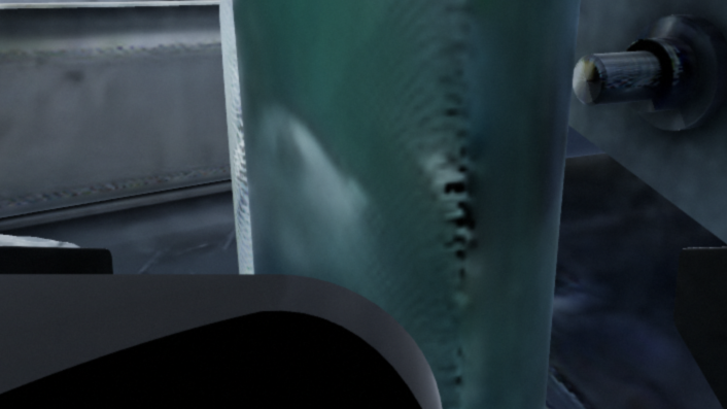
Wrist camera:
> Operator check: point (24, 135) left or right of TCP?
I'm going with left.
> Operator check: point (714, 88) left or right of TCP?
I'm going with right.
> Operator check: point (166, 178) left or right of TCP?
I'm going with left.
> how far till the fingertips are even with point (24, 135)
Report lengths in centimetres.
Something like 22.9 cm.
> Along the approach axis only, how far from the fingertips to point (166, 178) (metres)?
That'd be 0.275 m.
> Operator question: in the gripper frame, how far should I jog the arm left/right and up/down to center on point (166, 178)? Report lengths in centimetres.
The gripper should go 14.4 cm left and 4.7 cm down.
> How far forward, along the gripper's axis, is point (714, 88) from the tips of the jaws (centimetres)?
Looks like 7.7 cm.
